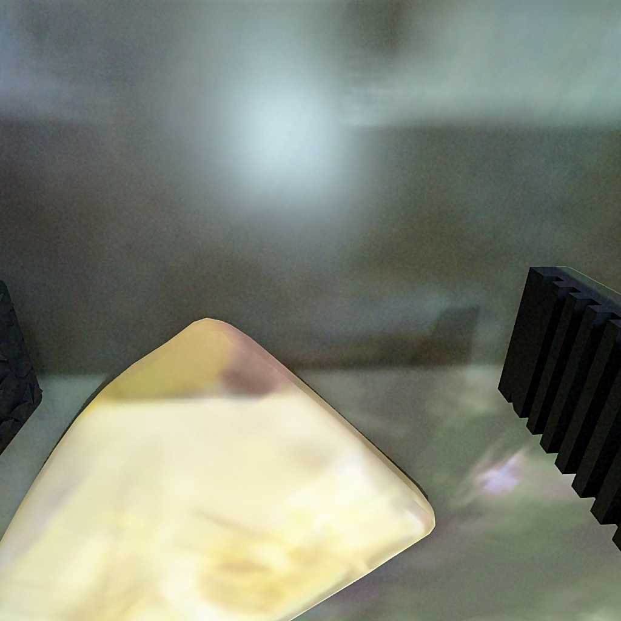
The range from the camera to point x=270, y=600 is 4.5 inches.
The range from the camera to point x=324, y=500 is 3.9 inches.
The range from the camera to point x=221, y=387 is 3.2 inches.
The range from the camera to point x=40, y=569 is 4.0 inches.
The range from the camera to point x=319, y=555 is 4.2 inches.
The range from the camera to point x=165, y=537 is 3.9 inches.
